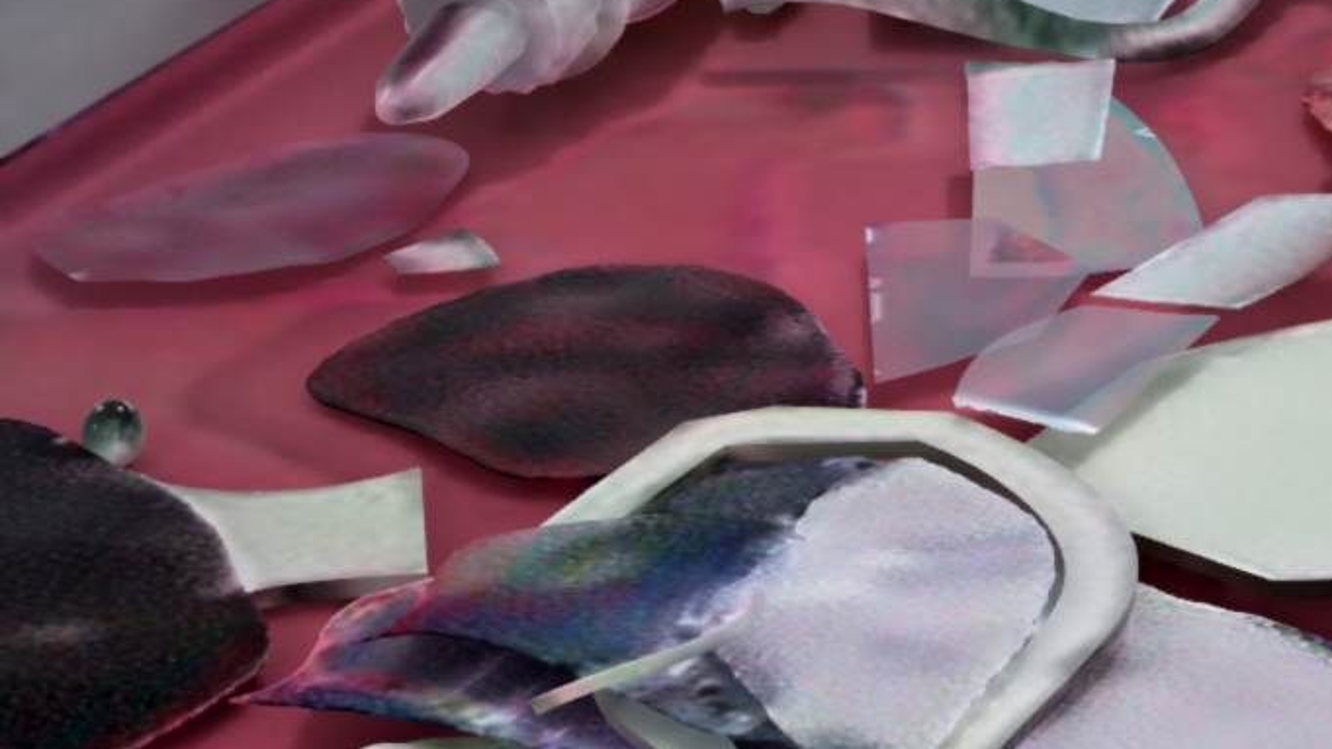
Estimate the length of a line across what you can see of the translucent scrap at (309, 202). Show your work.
Physical span ≈ 6.1 cm
Edges: (31, 246), (461, 179)
Apparent span = √((461 - 31)² + (246 - 179)²) = 435 px
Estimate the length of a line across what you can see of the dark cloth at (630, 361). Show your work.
Physical span ≈ 6.1 cm
Edges: (379, 422), (815, 318)
Apparent span = √((815 - 379)² + (422 - 318)²) = 448 px
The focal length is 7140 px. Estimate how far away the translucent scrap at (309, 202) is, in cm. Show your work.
Depth = focal length · physical span / apparent span = 7140 · 6.1 / 435 = 100.1 cm
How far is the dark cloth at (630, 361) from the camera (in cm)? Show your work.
Depth = focal length · physical span / apparent span = 7140 · 6.1 / 448 = 97.2 cm
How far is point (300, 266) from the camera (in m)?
0.976
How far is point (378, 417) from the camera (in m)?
0.932
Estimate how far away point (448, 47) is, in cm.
98.9
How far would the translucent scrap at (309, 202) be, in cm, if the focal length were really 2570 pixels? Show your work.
Depth = focal length · physical span / apparent span = 2570 · 6.1 / 435 = 36.0 cm
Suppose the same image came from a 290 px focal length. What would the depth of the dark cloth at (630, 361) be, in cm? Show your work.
Depth = focal length · physical span / apparent span = 290 · 6.1 / 448 = 3.9 cm
